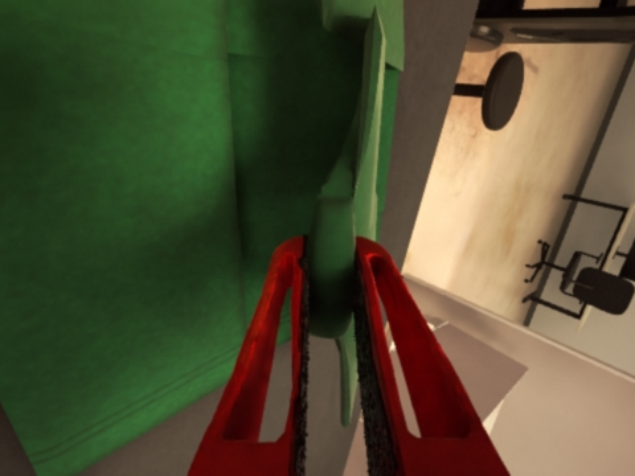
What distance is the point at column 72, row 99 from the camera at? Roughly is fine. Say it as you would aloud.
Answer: nine centimetres
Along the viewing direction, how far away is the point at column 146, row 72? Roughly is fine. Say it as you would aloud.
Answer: ten centimetres
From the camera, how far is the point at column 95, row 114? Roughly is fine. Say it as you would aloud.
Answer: ten centimetres
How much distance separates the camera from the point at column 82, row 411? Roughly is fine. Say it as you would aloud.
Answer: thirteen centimetres
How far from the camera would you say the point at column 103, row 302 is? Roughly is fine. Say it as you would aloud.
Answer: twelve centimetres
